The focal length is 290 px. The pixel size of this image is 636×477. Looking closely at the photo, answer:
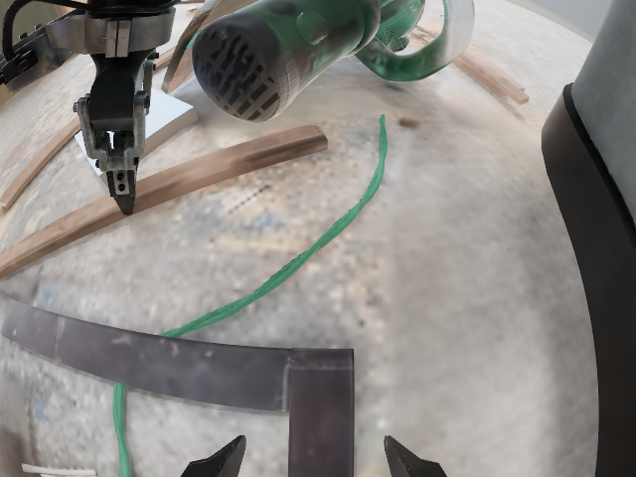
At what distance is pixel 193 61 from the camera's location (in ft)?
0.552

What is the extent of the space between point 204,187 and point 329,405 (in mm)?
182

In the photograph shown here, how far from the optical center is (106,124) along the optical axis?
0.116 m

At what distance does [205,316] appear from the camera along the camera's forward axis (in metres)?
0.163

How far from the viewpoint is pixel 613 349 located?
0.258 ft

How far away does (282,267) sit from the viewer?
18.1cm

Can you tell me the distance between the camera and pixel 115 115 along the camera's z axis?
109 mm

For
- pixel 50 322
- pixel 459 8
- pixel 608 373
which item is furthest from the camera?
pixel 459 8

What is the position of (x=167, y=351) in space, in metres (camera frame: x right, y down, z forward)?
(-0.091, 0.068, 0.149)

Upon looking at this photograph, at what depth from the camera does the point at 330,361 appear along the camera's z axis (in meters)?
0.145

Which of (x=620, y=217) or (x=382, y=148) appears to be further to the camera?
(x=382, y=148)

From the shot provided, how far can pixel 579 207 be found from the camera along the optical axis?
0.117 metres

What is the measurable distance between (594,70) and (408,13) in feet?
0.734

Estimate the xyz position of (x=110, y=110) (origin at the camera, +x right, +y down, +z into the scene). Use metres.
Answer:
(-0.100, -0.062, 0.105)

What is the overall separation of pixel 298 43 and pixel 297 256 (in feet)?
0.467

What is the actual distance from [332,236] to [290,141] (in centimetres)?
8.9

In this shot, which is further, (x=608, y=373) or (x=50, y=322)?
(x=50, y=322)
